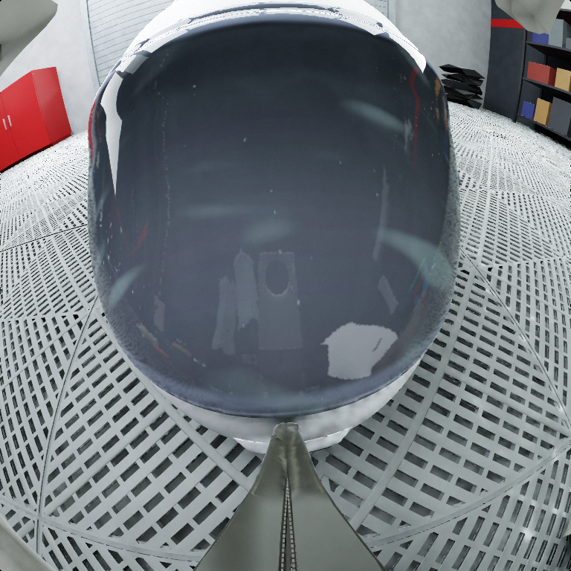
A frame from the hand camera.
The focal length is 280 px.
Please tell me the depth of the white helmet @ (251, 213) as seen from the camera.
Close to 76 millimeters.

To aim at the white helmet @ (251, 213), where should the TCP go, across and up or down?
Shift it 10 millimeters to the left and 73 millimeters up.

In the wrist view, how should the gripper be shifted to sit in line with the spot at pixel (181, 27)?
37 millimeters to the left and 144 millimeters up, then it's aligned.

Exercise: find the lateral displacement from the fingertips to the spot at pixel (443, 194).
Roughly 63 millimeters to the right.

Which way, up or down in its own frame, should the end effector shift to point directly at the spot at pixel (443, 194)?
In the gripper frame, the vertical direction toward the spot at pixel (443, 194) is up.

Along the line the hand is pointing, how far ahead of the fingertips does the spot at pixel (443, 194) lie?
Looks like 39 millimeters.

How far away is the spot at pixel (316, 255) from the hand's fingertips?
Looks like 64 millimeters.

